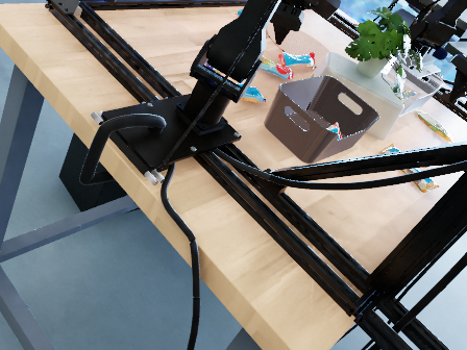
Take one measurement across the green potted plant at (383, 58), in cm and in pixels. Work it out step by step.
Real size ≈ 13.6 cm
Endpoints: (369, 79), (407, 23)
Size in the image = √((407 − 369)² + (79 − 23)²) = 68 px
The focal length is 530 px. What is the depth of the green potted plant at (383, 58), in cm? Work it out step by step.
Depth = focal length × real size / size in the image = 530 × 13.6 / 68 = 106.0 cm
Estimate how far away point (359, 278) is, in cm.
71.2
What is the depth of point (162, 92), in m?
0.902
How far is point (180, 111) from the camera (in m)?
0.821
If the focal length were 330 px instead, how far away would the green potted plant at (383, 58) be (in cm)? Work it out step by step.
Depth = focal length × real size / size in the image = 330 × 13.6 / 68 = 66.0 cm
